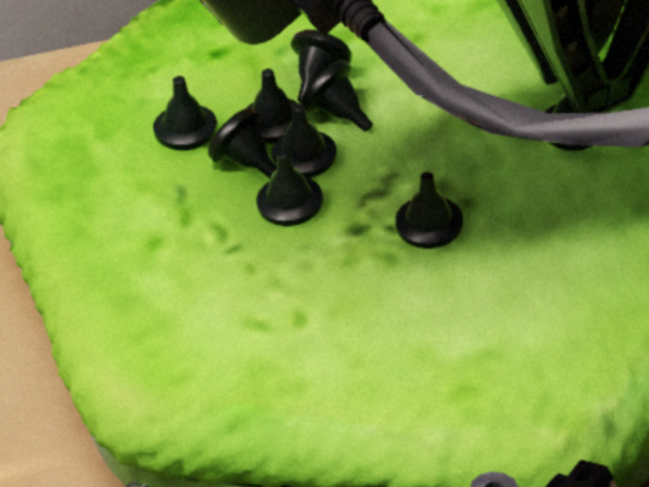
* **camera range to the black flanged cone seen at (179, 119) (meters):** 0.57
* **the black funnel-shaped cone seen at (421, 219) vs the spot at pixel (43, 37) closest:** black funnel-shaped cone seen at (421, 219)
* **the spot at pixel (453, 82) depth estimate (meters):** 0.44
